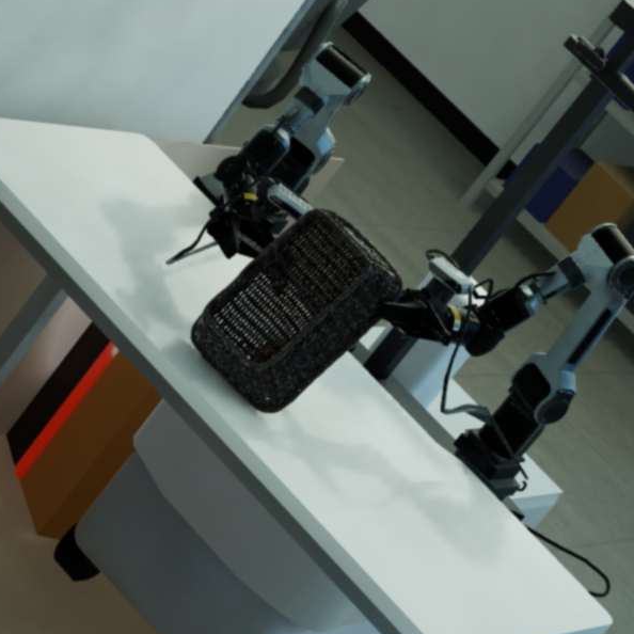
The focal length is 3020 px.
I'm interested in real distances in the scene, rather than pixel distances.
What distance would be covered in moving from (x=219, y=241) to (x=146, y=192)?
0.436 meters

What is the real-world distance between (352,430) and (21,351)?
2.634 feet

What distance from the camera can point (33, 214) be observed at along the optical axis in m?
4.601

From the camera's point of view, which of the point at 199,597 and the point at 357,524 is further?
the point at 199,597

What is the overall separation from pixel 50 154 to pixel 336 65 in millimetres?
480

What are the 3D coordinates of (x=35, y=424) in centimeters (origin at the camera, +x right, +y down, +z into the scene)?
(-52.7, 20.1, 566.7)

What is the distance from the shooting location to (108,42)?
16.458 ft

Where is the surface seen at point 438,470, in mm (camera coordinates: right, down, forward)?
(193, 244, 4813)

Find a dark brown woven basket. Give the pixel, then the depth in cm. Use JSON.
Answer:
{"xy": [318, 346], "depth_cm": 450.6}

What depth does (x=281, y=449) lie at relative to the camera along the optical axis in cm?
447.5

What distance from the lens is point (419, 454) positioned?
481.9 cm

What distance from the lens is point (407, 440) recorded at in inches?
190.24

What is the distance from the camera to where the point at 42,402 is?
5683 millimetres

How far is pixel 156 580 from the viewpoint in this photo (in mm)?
5271

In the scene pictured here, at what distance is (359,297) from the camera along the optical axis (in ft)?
14.752

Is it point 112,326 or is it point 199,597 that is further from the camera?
point 199,597

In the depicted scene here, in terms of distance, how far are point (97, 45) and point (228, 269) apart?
43.6 centimetres

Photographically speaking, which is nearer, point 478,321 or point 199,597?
point 478,321
